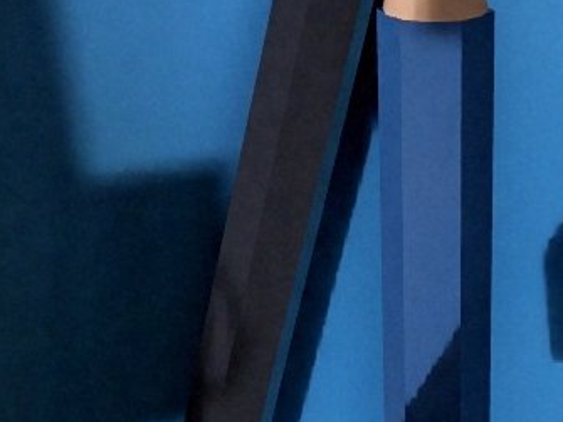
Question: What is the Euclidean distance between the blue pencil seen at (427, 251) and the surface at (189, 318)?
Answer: Close to 3.9 cm.

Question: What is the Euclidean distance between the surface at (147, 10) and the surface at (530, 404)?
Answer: Close to 5.6 cm.

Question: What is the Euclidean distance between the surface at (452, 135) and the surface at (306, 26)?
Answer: Close to 2.1 cm.

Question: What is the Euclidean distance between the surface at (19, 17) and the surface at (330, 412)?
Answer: Close to 4.8 cm.

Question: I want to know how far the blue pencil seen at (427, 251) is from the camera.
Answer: Maybe 9.4 cm.

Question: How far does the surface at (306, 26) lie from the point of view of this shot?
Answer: Looks like 10.8 cm.

